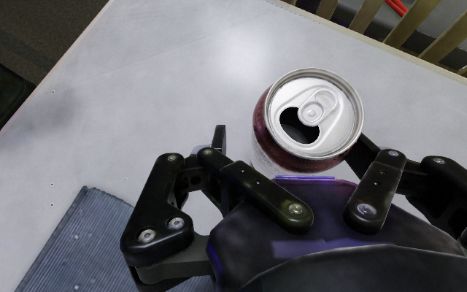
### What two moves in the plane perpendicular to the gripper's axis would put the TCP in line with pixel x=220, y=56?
Move 5.9 centimeters left and 3.6 centimeters up.

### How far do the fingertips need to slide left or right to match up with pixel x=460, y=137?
For pixel x=460, y=137: 20.7 centimeters right.

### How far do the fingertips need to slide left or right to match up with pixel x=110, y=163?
For pixel x=110, y=163: 18.1 centimeters left.

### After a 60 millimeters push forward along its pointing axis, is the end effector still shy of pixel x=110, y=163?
No

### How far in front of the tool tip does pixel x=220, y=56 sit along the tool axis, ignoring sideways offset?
Around 13.4 centimeters forward.

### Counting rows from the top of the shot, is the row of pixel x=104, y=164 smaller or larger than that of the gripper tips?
The row number is larger for pixel x=104, y=164.

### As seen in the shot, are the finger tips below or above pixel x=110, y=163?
The finger tips appear above pixel x=110, y=163 in the shot.

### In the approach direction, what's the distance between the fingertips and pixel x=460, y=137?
Something like 5.8 centimeters.

